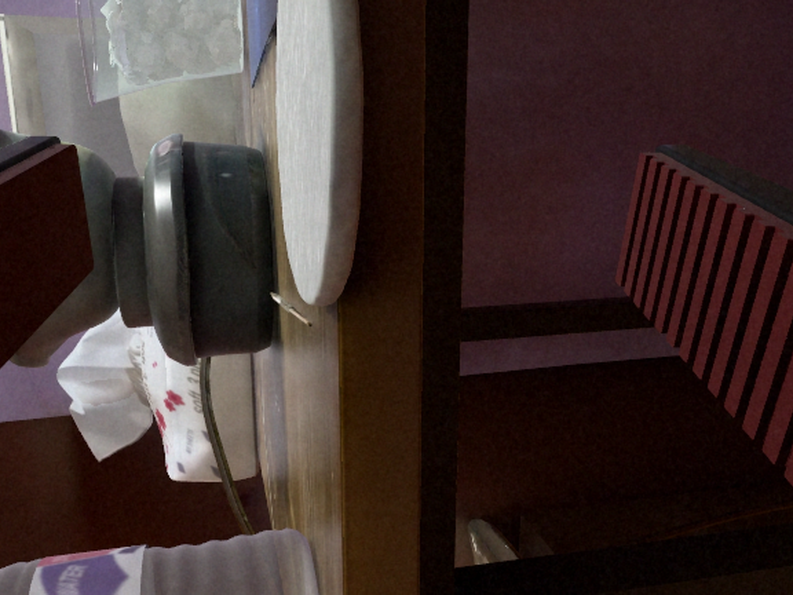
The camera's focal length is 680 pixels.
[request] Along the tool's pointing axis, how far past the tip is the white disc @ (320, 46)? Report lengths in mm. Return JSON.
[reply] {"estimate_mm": 35}
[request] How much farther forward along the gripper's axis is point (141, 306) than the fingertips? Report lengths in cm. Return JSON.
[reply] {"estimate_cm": 21.4}
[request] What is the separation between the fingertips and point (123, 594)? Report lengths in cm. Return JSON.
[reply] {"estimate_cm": 18.8}
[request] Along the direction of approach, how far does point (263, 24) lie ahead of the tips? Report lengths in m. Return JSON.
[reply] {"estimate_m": 0.213}
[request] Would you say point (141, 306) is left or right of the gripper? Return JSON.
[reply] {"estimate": "left"}
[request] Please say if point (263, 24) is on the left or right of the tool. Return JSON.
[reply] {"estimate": "left"}
